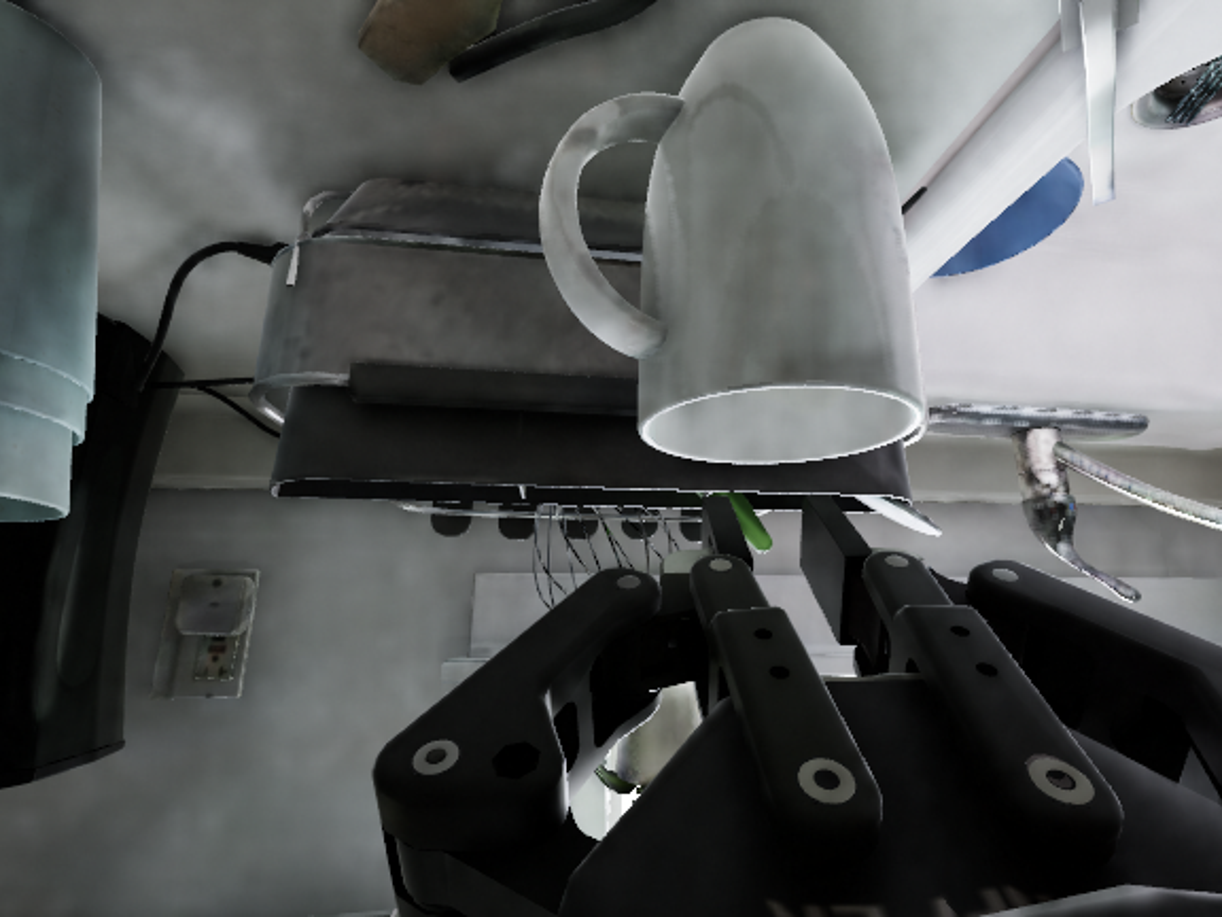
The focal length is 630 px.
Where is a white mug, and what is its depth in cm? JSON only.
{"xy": [747, 281], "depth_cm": 18.2}
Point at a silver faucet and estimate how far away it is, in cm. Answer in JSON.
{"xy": [1038, 436], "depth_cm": 64.8}
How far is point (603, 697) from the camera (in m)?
0.12
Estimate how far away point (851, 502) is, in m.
0.33
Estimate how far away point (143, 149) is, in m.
0.30
